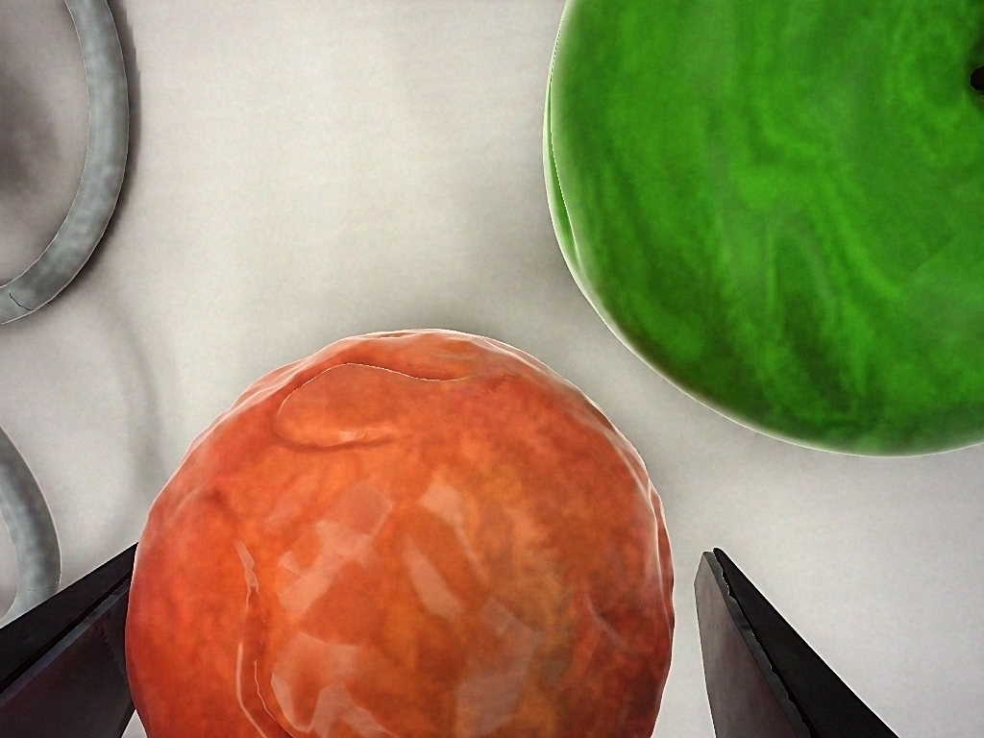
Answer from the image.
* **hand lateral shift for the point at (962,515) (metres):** right by 0.11
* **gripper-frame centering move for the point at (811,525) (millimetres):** right by 78, then down by 15
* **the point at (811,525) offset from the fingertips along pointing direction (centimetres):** 2
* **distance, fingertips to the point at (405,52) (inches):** 4
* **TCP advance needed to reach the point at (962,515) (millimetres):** 25
